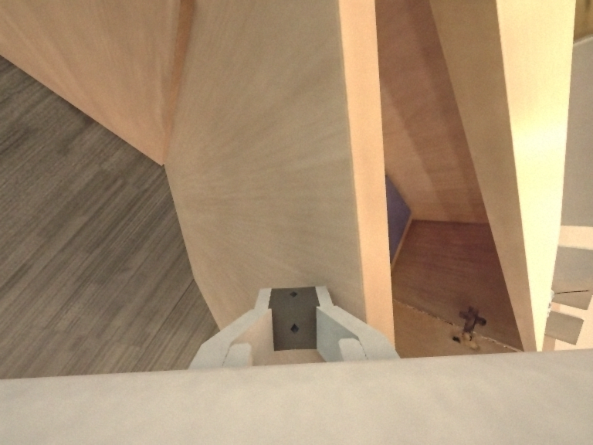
### The surface at (60, 341) and the surface at (340, 357): which is further from the camera?
the surface at (60, 341)

### How much extra depth does the surface at (520, 250) have over the surface at (306, 226), in cm?
approx. 8 cm

### Range to the surface at (121, 215), in cm?
approx. 68 cm

### Say the depth of the surface at (160, 157). (Unit: cm)
approx. 58 cm

### How far away from the viewer does the surface at (304, 351) sit, in cm?
approx. 12 cm

### Now find how far the surface at (306, 226) is from the surface at (520, 250). (Unit: cm)
approx. 20 cm

### Now find how far the surface at (340, 357) is from the surface at (160, 157). (Unit: cm)
approx. 71 cm

### What's the length of the vector from the surface at (304, 351) to the surface at (121, 215), in cm?
approx. 84 cm

